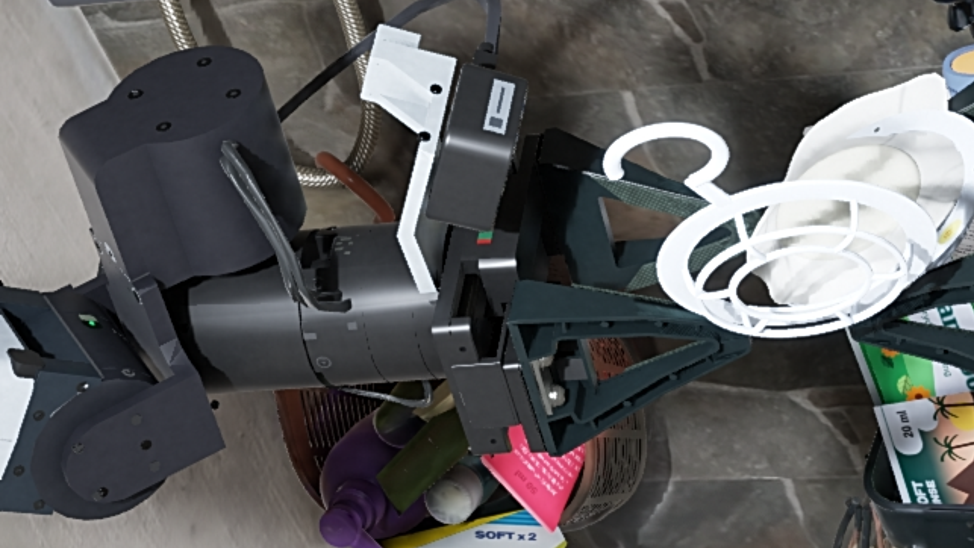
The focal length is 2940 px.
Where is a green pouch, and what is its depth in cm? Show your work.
Pixel: (406, 485)
Endpoints: (407, 442), (442, 476)
Size in the image = √((442 - 407)² + (476 - 442)²) = 49 px
Real size ≈ 2.6 cm
Distance from the camera = focal length · real size / size in the image = 2940 · 2.6 / 49 = 156.0 cm
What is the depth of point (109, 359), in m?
1.02
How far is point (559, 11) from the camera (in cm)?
146.8
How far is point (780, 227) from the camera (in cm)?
100.2
